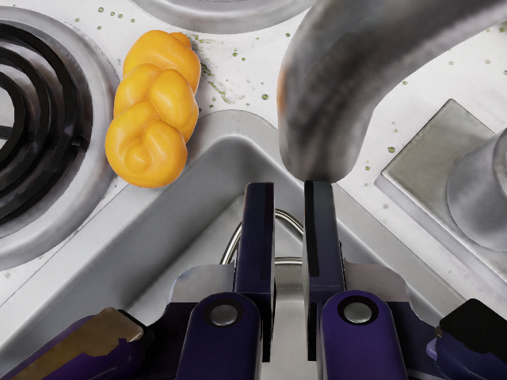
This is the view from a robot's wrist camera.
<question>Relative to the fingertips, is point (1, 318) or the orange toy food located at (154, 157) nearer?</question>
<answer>I'd say the orange toy food located at (154, 157).</answer>
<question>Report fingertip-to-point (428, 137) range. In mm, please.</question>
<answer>127 mm away.</answer>
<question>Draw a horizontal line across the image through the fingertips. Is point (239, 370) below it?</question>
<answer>Yes.</answer>
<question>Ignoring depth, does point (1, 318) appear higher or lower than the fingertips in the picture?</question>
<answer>In the picture, point (1, 318) appears lower than the fingertips.</answer>
